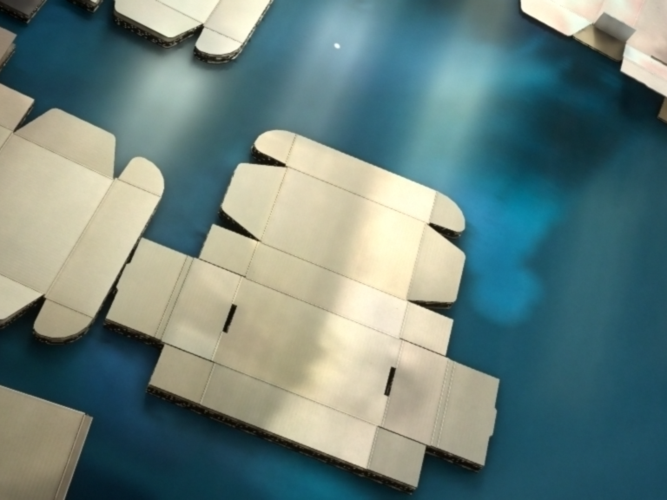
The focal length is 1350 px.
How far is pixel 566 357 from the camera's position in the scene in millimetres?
1464

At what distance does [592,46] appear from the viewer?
1.79 metres

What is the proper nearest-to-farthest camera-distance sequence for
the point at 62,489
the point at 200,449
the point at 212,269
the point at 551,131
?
the point at 62,489, the point at 200,449, the point at 212,269, the point at 551,131

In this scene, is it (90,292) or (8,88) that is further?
(8,88)

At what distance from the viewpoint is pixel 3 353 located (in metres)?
1.25

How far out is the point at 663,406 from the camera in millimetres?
1466

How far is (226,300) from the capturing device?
134.6 centimetres

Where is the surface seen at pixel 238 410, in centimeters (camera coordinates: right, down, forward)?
(-9.0, 15.1, 127.3)

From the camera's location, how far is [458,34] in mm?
1729

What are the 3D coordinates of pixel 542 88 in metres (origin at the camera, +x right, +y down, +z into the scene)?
(0.266, -0.206, 1.717)

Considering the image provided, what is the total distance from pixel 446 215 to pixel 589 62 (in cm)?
39.7

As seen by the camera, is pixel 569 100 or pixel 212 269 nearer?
pixel 212 269

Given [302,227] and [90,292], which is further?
[302,227]

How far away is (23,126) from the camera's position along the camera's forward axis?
1417 mm

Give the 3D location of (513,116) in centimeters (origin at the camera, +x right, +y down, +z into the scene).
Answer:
(22.3, -16.5, 166.8)

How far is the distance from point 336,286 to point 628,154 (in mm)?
493

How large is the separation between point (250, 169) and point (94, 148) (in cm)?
17.0

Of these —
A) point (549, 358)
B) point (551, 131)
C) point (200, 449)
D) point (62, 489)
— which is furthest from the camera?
point (551, 131)

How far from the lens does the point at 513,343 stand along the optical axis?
145.2cm

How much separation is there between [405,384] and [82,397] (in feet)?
1.06

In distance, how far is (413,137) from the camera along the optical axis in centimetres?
159.1

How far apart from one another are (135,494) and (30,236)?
283 mm

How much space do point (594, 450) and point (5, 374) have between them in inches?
23.71
